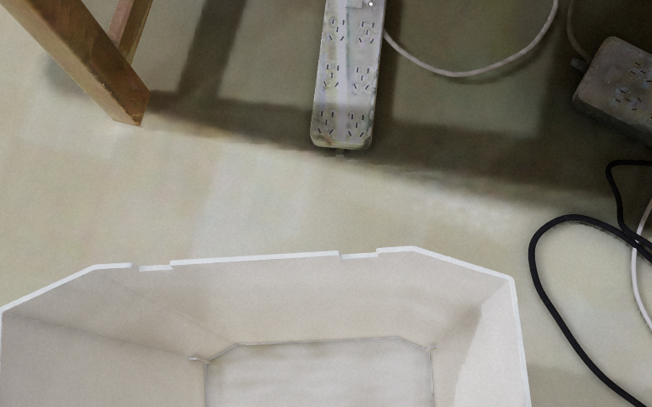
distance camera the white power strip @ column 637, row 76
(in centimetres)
The depth of the white power strip @ column 637, row 76 is 93.7 cm.
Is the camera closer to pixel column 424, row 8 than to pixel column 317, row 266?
No.
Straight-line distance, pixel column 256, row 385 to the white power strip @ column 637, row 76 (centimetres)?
The segment joining pixel column 256, row 385 and the white power strip @ column 637, row 76 has a length of 56.8 cm.
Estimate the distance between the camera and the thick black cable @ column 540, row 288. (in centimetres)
The range from the camera to the thick black cable @ column 540, row 288 is 90.5 cm.
